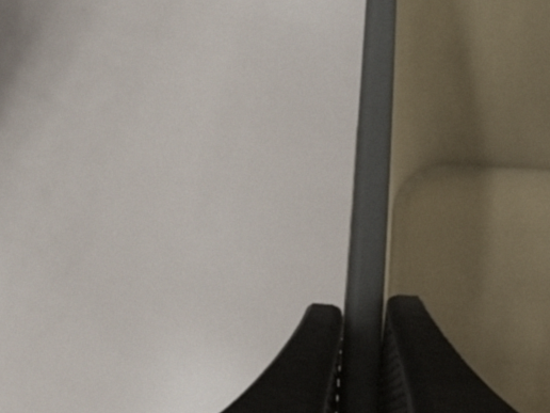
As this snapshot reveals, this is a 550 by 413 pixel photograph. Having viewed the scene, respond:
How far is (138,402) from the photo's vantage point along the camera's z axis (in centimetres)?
31.7

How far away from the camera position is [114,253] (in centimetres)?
34.4

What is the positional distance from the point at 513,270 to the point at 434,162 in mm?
73

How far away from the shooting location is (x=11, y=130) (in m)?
0.377

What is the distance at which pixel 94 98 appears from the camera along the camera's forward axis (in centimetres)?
37.7

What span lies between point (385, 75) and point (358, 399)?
6.5 cm

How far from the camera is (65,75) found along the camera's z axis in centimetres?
38.5

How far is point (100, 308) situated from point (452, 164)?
0.697ft

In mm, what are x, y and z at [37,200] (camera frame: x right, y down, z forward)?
(-146, -2, 360)

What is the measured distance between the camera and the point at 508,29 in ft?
0.720

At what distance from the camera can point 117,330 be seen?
0.330 meters

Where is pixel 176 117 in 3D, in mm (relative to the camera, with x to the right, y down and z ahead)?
(-60, -53, 366)

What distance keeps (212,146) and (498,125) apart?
0.162 metres

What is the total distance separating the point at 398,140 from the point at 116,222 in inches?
6.79

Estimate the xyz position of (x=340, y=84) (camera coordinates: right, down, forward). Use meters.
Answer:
(0.039, -0.072, 0.360)

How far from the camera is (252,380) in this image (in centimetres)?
31.4

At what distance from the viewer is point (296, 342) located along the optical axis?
98mm
